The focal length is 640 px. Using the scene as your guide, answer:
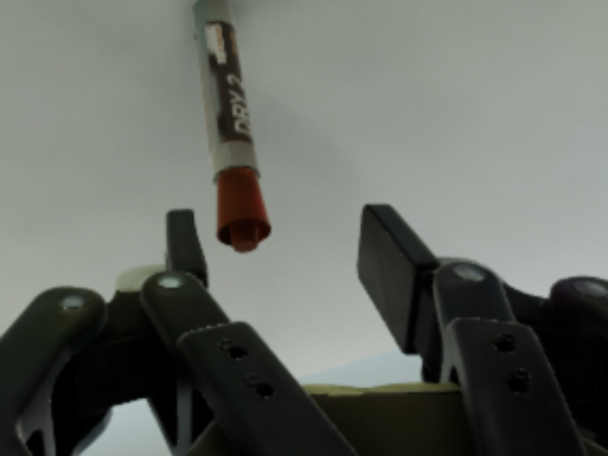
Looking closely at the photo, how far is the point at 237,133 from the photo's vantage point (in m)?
0.233

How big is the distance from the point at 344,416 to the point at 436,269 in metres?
0.054

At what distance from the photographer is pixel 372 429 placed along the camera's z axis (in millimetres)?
96

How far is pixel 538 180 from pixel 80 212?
0.965 ft

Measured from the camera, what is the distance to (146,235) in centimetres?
43.7

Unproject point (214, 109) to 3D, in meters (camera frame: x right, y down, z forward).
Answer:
(-0.034, -0.045, 0.239)

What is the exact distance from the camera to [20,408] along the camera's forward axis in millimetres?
88

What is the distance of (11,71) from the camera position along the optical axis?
28.4 cm

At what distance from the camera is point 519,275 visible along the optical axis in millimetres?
582

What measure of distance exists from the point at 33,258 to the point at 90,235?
5.5 cm

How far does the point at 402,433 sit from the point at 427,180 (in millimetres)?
345

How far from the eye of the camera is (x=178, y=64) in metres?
0.302

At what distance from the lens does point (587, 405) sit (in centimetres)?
14.1

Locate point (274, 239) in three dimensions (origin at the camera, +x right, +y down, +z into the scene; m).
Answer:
(-0.024, 0.008, 0.469)

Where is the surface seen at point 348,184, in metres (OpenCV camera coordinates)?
(0.025, -0.028, 0.420)

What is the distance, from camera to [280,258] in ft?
1.628
